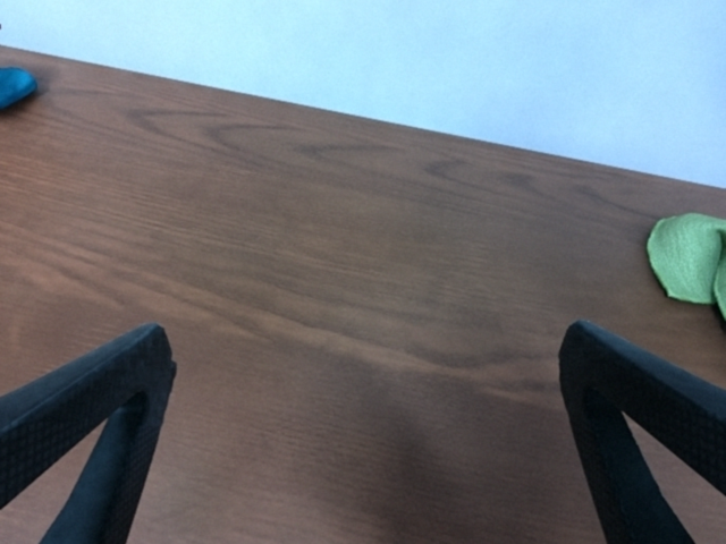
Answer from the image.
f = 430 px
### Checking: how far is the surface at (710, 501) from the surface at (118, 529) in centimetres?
30.9

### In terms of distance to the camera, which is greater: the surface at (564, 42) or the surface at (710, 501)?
surface at (564, 42)

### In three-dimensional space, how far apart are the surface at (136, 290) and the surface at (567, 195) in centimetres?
42.1

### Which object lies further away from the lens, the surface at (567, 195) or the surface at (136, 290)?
surface at (567, 195)

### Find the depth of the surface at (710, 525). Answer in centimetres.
24.0

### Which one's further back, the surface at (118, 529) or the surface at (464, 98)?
surface at (464, 98)

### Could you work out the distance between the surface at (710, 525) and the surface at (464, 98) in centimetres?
43.7

